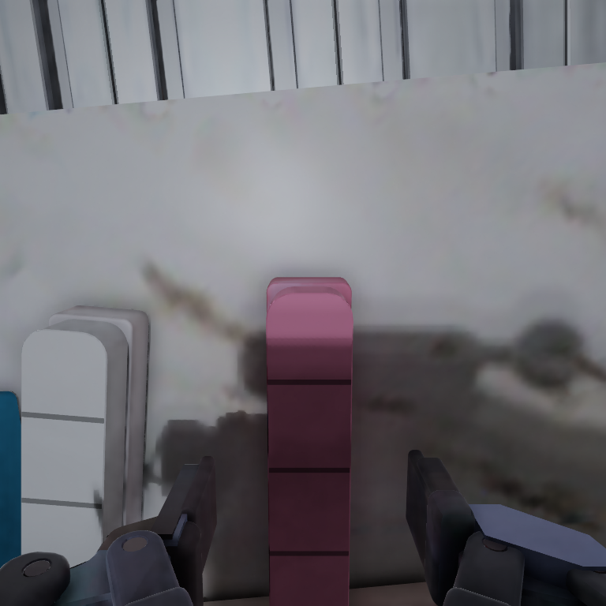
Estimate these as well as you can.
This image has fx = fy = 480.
Q1. Estimate how far from the lens pixel (468, 555) is.
Options: 102 mm | 168 mm
A1. 102 mm

Q2. Estimate how far from the lens the pink building block at (321, 356) is.
Options: 74 mm | 355 mm | 34 mm | 162 mm
A2. 162 mm

Q3. Estimate how far from the lens pixel (278, 3) is.
Options: 116 mm | 198 mm
A3. 198 mm

Q4. Estimate how far from the lens pixel (186, 479) is.
Options: 89 mm | 137 mm
A4. 137 mm

Q5. Estimate how far from the lens pixel (306, 461) is.
Options: 168 mm | 293 mm
A5. 168 mm

